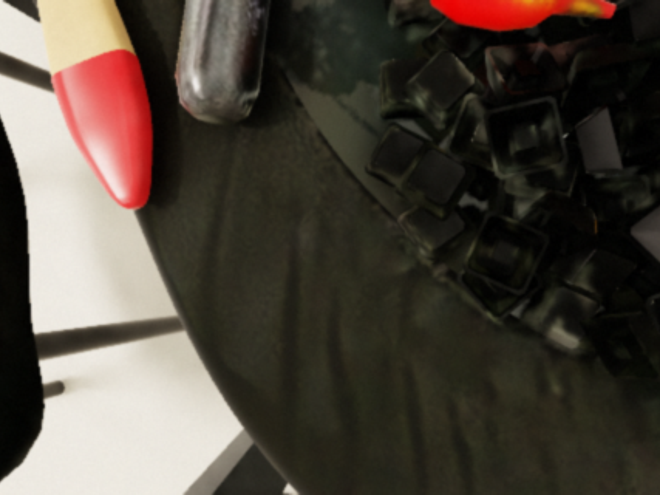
**The wooden paintbrush @ (105, 122) is how far from the camera in centimeters?**
14.9

**From where this photo was taken, how far away is pixel (44, 325) in centimeters?**
67.7

**Tell me the distance between pixel (206, 300) and the wooden paintbrush @ (105, 122). Report lengths in centimeters.**
6.4

**Estimate the distance between the camera and pixel (520, 392). Report lengths in centimeters.**
13.9

**Can you measure pixel (260, 135) to pixel (520, 392) in centimeters?**
11.4

**What is the depth value of pixel (206, 300) in centimeters?**
15.7

**what is distance between pixel (336, 139) and pixel (44, 325)
Report lengths in centimeters.**
68.3

